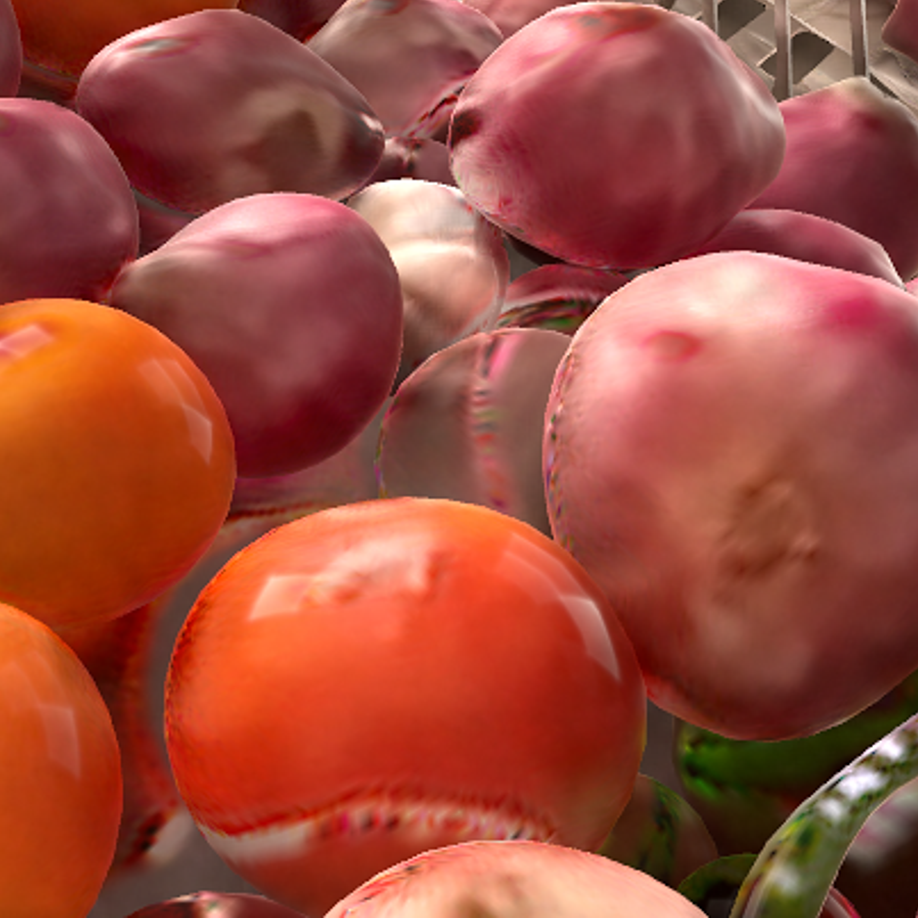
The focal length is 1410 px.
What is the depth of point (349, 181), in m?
0.233
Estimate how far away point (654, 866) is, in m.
0.156
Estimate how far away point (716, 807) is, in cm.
16.7
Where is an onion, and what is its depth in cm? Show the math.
Pixel: (741, 468)
Opposite edges: (653, 271), (900, 681)
Span in pixels = sqrt((900 - 653)^2 + (681 - 271)^2) = 479 px
Actual span: about 4.9 cm
Distance = focal length * actual span / span in pixels = 1410 * 4.9 / 479 = 14.4 cm
